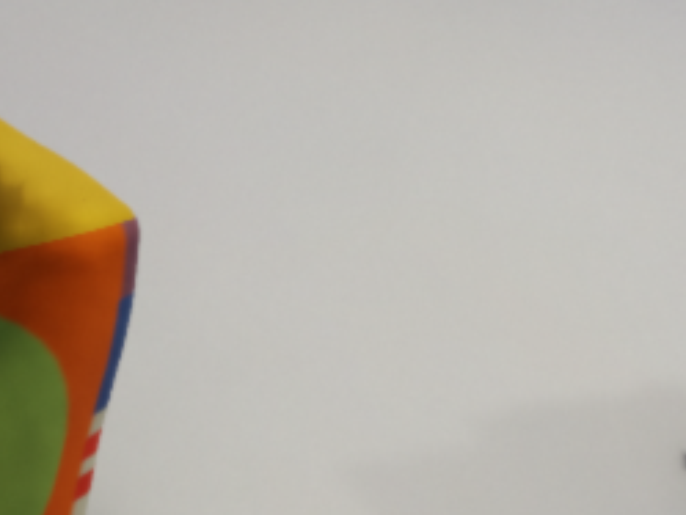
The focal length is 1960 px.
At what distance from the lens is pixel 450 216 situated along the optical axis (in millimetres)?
453

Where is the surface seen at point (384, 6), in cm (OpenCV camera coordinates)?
(1.2, -7.4, 57.8)

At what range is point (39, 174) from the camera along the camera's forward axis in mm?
246

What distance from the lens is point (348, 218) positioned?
0.44 meters

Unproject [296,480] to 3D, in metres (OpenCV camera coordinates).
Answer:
(-0.008, 0.038, 0.339)

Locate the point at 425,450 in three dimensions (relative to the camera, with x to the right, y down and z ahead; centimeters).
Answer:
(1.5, 3.5, 35.7)

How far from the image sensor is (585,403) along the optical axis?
386mm

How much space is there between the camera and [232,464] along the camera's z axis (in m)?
0.34

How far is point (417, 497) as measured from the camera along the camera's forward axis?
342 millimetres

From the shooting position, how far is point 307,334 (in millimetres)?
387

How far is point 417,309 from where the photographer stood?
40.7 centimetres

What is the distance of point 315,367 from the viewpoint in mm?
376
